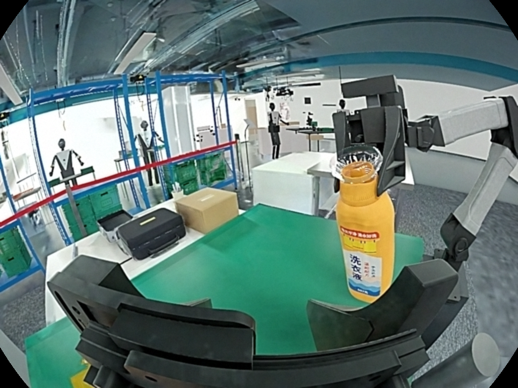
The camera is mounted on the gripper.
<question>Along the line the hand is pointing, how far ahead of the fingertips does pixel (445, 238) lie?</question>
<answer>164 mm</answer>
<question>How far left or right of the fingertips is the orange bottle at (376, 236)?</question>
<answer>right by 148 mm</answer>
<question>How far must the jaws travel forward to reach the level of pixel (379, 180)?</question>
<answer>93 mm</answer>
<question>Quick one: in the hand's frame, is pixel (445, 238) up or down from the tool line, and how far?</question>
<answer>down by 72 mm</answer>
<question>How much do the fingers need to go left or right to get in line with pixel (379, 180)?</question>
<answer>right by 134 mm</answer>
